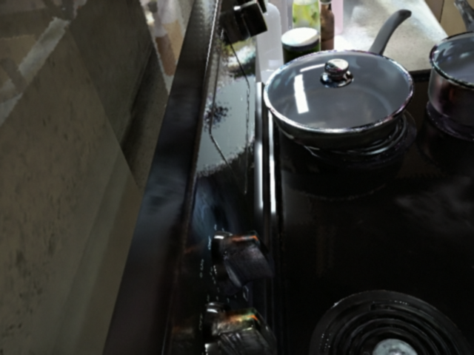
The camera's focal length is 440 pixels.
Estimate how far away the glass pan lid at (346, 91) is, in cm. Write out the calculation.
Physical span ≈ 26.3 cm
Endpoints: (263, 91), (414, 91)
Apparent span = 414 - 263 = 151 px
Depth = focal length * physical span / apparent span = 440 * 26.3 / 151 = 76.6 cm
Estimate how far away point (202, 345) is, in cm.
31.0
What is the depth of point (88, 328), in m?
0.40
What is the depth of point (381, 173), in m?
0.74
